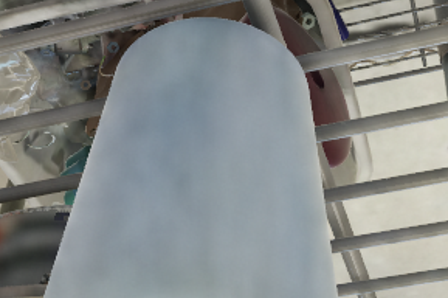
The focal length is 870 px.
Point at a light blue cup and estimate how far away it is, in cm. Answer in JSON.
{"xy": [214, 235], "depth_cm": 12.2}
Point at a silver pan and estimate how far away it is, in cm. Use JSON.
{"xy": [11, 253], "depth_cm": 19.0}
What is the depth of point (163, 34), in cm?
15.7
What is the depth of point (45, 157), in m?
0.943
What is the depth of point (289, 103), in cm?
15.2
